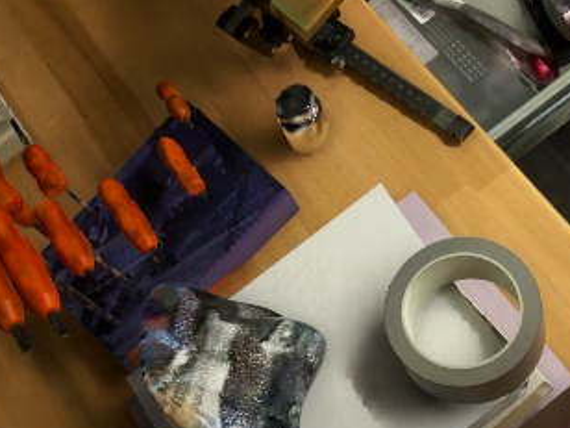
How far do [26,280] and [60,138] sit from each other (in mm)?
328

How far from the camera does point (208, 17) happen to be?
1.082 m

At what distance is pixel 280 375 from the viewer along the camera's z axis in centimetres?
81.2

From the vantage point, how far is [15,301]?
0.748m

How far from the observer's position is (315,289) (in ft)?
2.837

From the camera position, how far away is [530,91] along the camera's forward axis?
1.096 meters

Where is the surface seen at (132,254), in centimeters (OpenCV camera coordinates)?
(-11.6, 3.1, 92.9)

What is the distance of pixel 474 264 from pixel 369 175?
0.189 meters

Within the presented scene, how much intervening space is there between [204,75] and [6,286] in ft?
1.192

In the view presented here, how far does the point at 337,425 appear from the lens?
2.709ft

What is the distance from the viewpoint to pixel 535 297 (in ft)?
2.528

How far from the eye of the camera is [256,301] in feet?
2.855

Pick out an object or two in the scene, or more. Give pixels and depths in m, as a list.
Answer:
- hex key (39, 158): 0.858 m
- digital calipers (330, 32): 1.012 m
- crumpled glossy bag (241, 371): 0.806 m
- duct tape roll (513, 276): 0.780 m

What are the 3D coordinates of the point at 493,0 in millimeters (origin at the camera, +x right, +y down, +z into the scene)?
(208, -213, 1180)

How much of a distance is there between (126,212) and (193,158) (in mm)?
108
